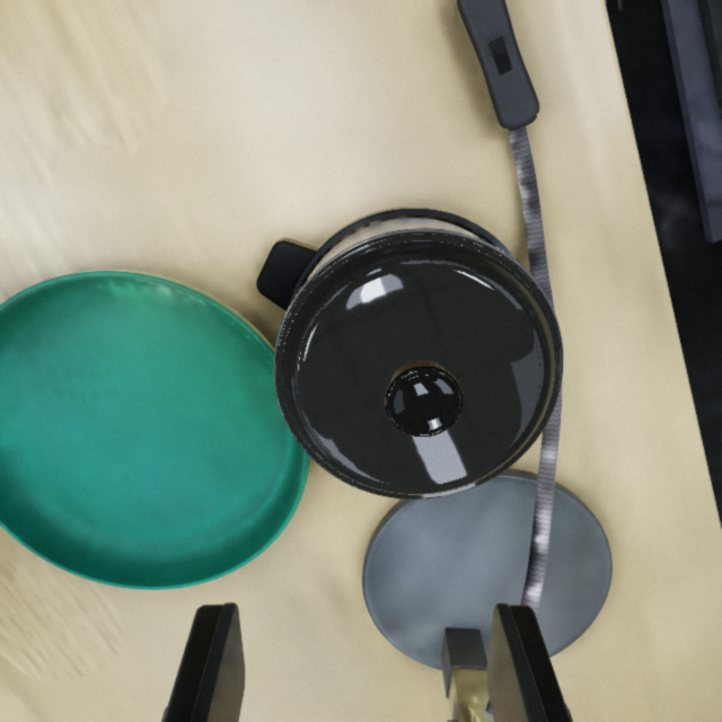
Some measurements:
The black lamp cord switch @ (501, 94) has a depth from the camera of 26.8 cm.
The depth of the surface at (345, 507) is 36.4 cm.
As the crow flies, the surface at (473, 555) to the black lamp cord switch @ (501, 94) is 24.8 cm.
In this image, the depth of the surface at (202, 199) is roughly 30.1 cm.
